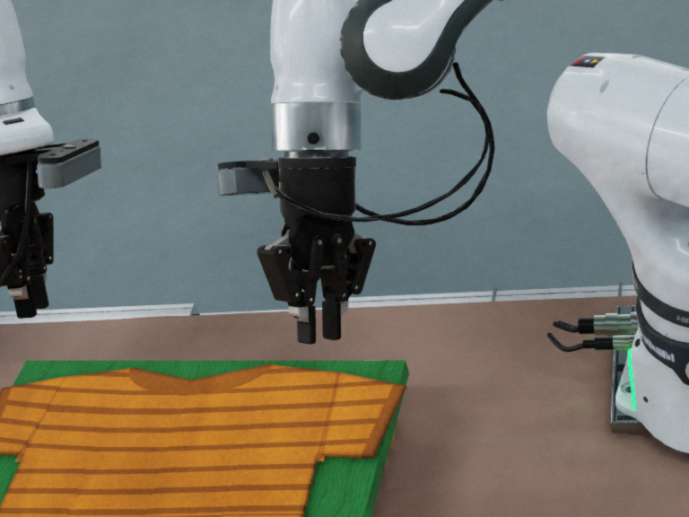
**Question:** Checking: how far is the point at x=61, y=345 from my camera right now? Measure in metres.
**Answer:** about 1.71 metres

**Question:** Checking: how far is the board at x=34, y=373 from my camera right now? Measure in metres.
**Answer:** about 1.56 metres

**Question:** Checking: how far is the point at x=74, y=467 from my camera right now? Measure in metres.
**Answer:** about 1.42 metres

